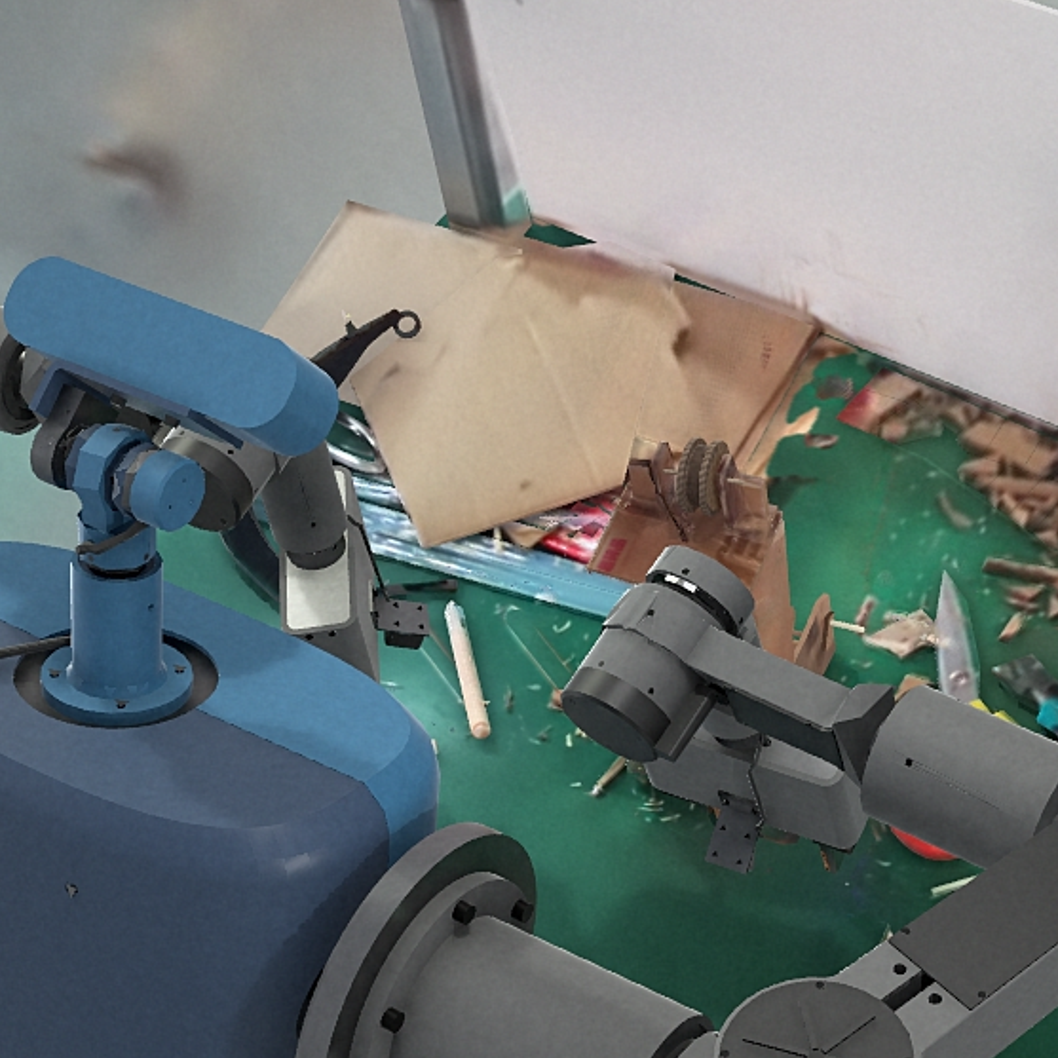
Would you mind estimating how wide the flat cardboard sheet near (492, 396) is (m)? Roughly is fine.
about 0.2 m
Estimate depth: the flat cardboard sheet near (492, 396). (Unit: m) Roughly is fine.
about 1.9 m
